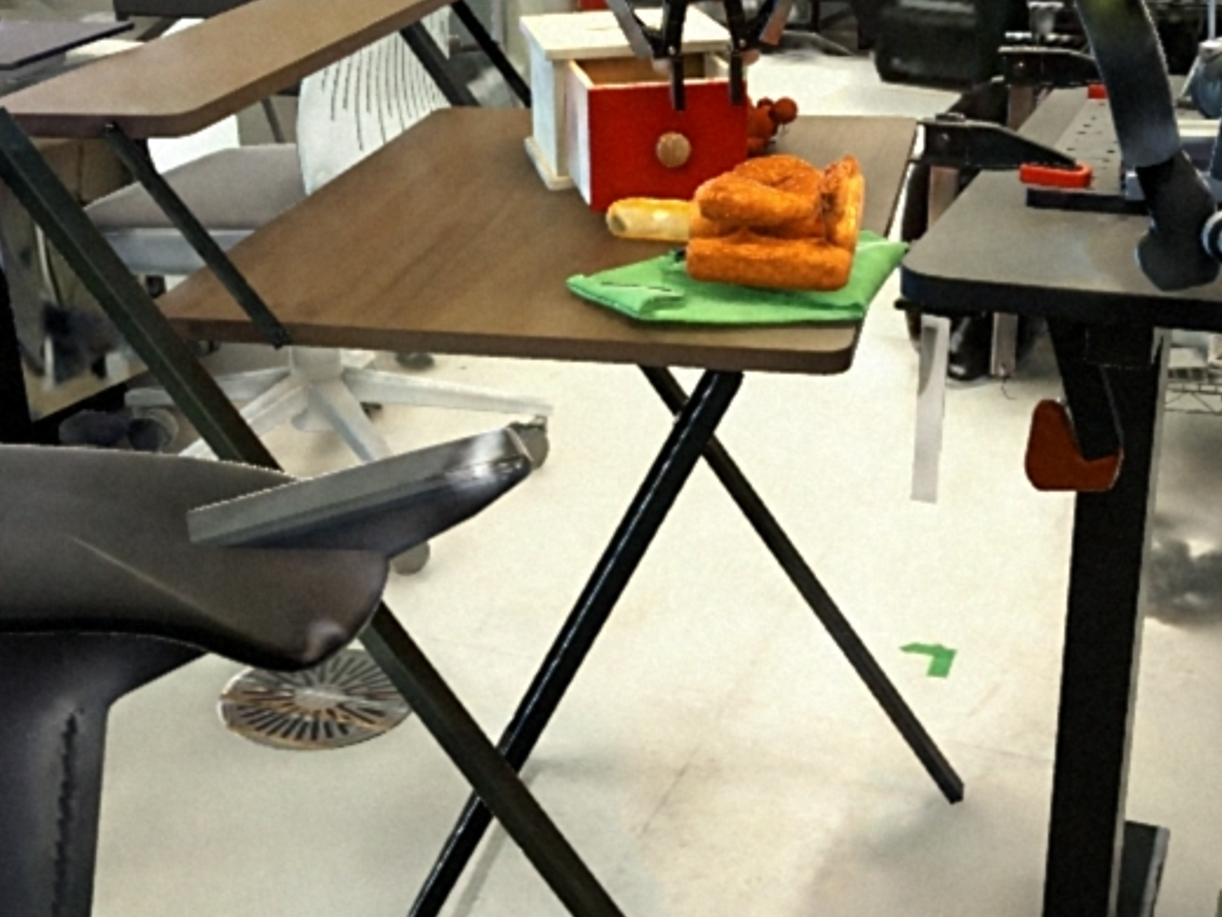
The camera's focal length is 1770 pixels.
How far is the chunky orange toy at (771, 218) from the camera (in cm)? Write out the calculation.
True size ≈ 10.2 cm
Edges: (691, 211), (859, 226)
Size in pixels = √((859 − 691)² + (226 − 211)²) = 169 px
Distance from the camera = focal length × true size ÷ size in pixels = 1770 × 10.2 ÷ 169 = 106.8 cm
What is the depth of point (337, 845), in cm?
177.5
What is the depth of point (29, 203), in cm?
106.4
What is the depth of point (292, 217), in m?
1.319
